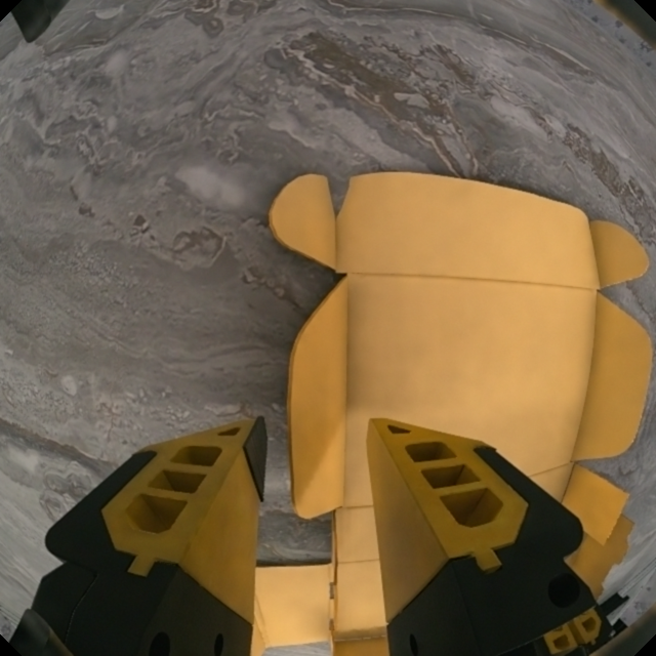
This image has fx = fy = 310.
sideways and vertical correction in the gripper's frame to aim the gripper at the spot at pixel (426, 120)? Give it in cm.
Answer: right 5.1, up 10.6
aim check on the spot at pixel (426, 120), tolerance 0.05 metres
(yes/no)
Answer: no
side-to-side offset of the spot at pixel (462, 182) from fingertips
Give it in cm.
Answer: right 5.9
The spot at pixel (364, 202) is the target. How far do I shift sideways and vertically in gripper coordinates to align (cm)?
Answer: right 2.0, up 6.6
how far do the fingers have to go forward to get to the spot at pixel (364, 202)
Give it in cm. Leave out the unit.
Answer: 4.9
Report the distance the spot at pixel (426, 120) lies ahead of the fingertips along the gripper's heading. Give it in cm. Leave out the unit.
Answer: 6.9
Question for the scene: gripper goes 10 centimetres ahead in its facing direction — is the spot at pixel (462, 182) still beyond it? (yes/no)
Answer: no
